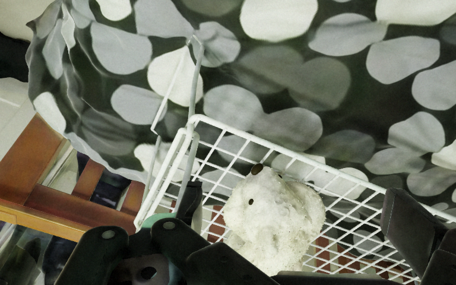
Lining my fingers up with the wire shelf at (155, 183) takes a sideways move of five inches to the left.
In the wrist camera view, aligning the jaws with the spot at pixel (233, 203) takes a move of one inch to the left and four inches down.
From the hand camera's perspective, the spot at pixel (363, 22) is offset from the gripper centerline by four inches up.
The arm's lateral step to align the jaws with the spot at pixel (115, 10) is seven inches to the left.
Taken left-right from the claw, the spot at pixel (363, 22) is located five inches to the right.
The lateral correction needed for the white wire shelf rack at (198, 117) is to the left.
